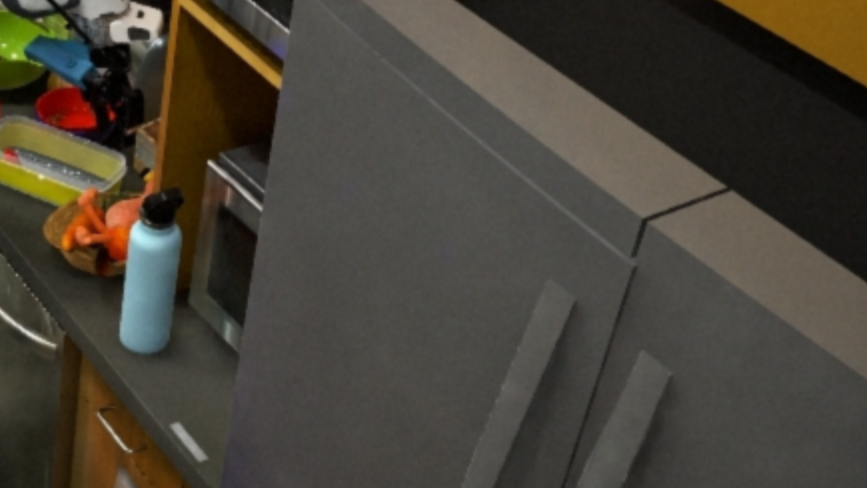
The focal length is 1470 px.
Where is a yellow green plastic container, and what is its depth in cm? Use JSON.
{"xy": [38, 171], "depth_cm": 235.9}
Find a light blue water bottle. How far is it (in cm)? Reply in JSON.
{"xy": [154, 277], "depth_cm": 204.6}
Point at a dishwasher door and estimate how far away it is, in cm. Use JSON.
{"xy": [24, 377], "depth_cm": 235.5}
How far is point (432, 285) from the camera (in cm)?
111.4
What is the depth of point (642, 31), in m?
1.213
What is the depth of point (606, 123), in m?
1.023
